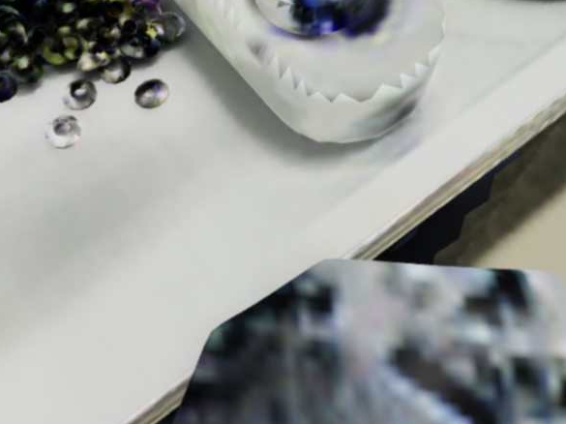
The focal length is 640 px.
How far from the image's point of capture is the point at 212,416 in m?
0.109

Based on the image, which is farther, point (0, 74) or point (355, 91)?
point (0, 74)

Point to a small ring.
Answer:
(79, 89)

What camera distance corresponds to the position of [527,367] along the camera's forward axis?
10.9 centimetres

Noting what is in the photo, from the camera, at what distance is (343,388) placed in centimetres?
10.8

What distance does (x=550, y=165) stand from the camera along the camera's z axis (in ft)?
1.288

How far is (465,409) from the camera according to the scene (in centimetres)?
10.6

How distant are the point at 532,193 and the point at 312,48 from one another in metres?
0.277

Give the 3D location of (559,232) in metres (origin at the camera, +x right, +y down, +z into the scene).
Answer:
(0.162, 0.012, 0.377)

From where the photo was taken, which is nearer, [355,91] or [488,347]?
[488,347]

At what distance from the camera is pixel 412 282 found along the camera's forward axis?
4.57 inches

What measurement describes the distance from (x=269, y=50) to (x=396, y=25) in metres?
0.031

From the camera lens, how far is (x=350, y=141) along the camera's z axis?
0.554 feet

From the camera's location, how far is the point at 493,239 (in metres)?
0.382

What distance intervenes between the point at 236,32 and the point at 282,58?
15 millimetres

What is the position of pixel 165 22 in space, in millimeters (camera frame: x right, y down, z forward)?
(-33, -53, 179)

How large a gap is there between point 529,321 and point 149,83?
0.379ft

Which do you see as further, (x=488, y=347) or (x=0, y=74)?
(x=0, y=74)
